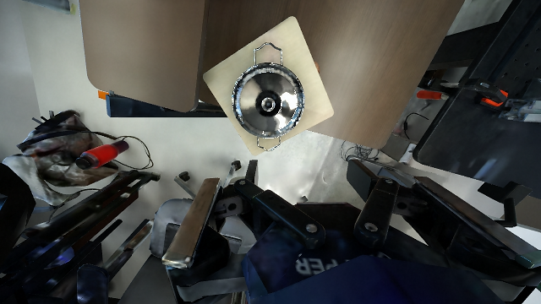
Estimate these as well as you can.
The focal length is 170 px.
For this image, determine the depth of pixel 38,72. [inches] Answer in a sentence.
From the viewpoint of this photo, pixel 38,72 is 38.5 in away.
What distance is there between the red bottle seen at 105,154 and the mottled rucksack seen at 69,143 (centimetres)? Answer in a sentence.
The real-world distance between the red bottle seen at 105,154 and the mottled rucksack seen at 69,143 is approximately 24.3 cm.
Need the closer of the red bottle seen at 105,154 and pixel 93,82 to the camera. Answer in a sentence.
Comparing the red bottle seen at 105,154 with pixel 93,82, the nearer to the camera is pixel 93,82.
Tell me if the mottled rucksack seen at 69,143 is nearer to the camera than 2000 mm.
yes
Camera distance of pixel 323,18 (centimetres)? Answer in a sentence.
Looking through the camera, pixel 323,18 is about 31.3 cm away.
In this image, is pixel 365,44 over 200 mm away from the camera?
yes
